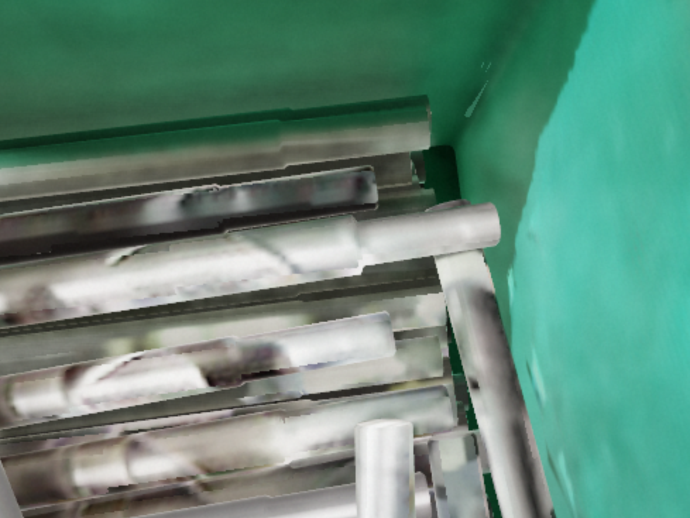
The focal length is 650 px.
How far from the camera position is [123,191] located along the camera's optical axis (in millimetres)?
151

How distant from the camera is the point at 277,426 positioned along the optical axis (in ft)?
0.420

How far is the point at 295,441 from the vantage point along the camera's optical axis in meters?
0.128

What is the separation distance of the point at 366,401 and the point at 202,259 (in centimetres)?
4.3

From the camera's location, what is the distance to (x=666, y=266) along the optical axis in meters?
0.084

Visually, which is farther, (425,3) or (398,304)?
(398,304)

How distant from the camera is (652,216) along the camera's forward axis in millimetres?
86

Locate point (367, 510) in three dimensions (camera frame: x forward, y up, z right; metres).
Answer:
(0.117, -0.045, 0.004)

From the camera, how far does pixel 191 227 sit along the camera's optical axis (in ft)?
0.450

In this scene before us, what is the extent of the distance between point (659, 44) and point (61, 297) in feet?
0.366

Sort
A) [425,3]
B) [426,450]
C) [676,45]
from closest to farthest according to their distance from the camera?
[676,45] < [425,3] < [426,450]

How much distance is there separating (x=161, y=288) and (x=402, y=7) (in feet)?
0.234

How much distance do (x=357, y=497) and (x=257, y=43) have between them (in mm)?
90

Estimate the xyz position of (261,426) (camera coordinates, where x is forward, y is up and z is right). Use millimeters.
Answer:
(128, -33, -16)

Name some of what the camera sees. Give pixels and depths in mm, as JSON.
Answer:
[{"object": "metal shaft", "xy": [116, 380], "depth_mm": 136}, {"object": "metal rod", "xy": [524, 469], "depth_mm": 131}]

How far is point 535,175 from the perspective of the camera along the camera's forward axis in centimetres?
13.2

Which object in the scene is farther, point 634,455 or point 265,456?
point 265,456

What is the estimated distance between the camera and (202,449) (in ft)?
0.418
